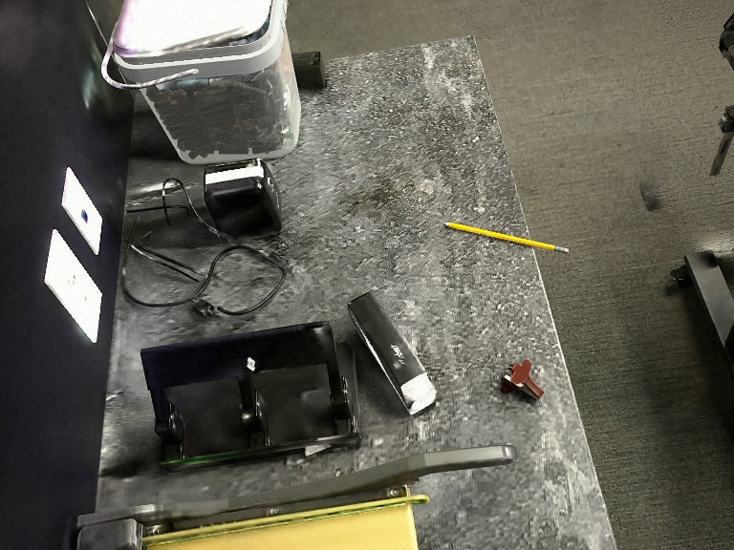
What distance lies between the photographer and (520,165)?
7.880 ft

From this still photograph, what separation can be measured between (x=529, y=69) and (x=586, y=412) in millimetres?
1211

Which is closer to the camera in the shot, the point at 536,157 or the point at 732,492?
the point at 732,492

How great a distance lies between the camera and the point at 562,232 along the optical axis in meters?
2.243

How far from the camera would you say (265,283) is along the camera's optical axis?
119.8 cm

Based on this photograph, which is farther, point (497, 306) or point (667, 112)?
point (667, 112)

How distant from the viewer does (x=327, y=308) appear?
1158mm

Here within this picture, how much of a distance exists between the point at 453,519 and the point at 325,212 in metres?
0.516

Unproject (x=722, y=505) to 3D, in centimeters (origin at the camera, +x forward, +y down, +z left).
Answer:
(177.0, 50.2, -77.1)

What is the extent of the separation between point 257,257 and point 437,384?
13.69 inches

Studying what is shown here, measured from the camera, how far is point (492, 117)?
4.360 feet

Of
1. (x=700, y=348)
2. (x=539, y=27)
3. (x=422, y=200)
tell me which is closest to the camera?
(x=422, y=200)

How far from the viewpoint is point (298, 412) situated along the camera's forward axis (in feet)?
3.459

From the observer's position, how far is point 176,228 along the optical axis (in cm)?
128.3

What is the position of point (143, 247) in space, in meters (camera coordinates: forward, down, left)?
(1.236, -0.041, 0.339)

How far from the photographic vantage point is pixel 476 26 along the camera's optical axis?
2787mm

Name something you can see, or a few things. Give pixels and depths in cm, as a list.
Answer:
- yellow pencil [565, 249]: 115.2 cm
- black electric pencil sharpener [251, 211]: 119.7 cm
- dark red staple remover [527, 384]: 101.6 cm
- black hole punch [295, 415]: 105.2 cm

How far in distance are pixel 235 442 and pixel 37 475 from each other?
9.50 inches
